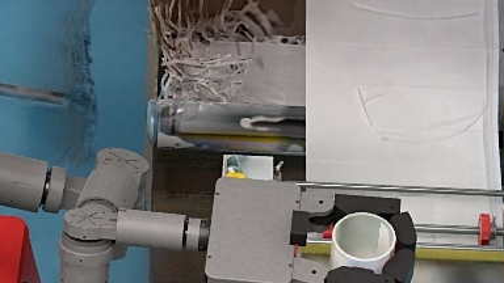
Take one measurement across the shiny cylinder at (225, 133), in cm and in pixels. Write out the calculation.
Real span ~ 7.8 cm
Edges: (225, 151), (227, 102)
Span in the image = sqrt((227 - 225)**2 + (151 - 102)**2) = 49 px
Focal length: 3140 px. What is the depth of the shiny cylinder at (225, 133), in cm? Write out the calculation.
Distance from the camera = focal length * real span / span in the image = 3140 * 7.8 / 49 = 499.8 cm
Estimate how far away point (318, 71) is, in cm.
473.1
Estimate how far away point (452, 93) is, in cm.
472.8
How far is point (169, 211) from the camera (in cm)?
522.8
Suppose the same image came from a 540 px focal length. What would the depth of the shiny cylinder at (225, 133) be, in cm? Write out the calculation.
Distance from the camera = focal length * real span / span in the image = 540 * 7.8 / 49 = 86.0 cm
